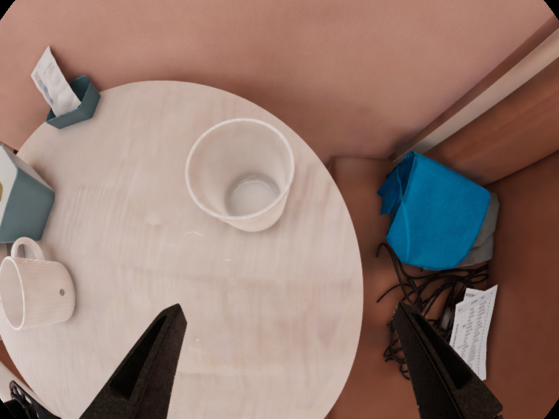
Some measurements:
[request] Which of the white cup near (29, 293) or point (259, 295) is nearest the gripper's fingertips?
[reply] point (259, 295)
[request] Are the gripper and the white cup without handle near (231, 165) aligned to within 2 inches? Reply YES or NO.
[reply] NO
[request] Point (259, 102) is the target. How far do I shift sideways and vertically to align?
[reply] left: 1.7 inches, then up: 4.4 inches
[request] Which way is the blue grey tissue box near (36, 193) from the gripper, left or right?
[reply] left
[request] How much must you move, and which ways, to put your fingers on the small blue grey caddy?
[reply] left: 13.0 inches, then up: 5.0 inches, then forward: 8.7 inches
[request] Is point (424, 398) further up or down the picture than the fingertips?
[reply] down
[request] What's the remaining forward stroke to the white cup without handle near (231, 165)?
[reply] 5.5 inches
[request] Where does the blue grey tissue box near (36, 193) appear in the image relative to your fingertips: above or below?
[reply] above
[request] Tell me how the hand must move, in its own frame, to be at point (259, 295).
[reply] left: 1.1 inches, then down: 3.3 inches, then forward: 4.1 inches
